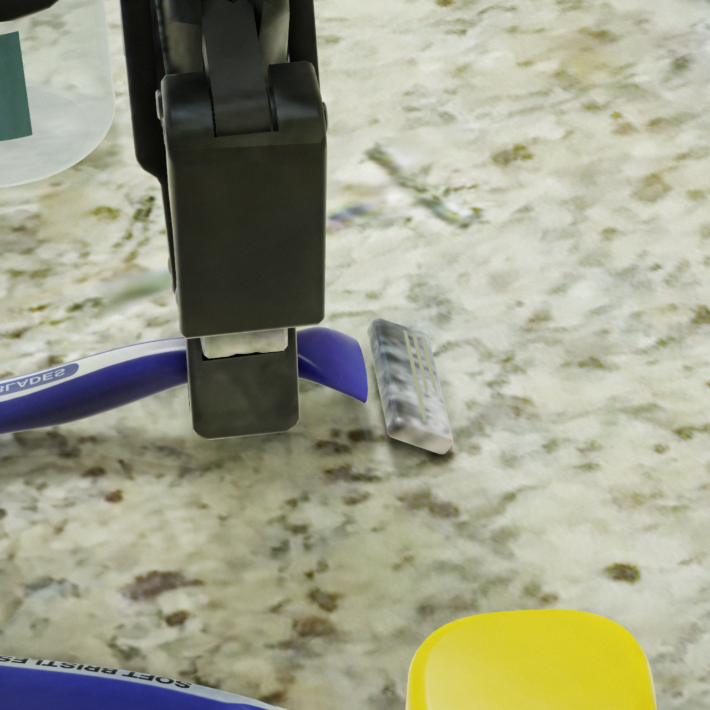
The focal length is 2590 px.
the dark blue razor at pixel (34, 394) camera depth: 53.9 cm.
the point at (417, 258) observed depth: 59.9 cm.
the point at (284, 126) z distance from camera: 43.3 cm.
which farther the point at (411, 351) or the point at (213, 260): The point at (411, 351).
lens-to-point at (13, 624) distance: 50.8 cm.
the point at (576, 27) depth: 67.8 cm.
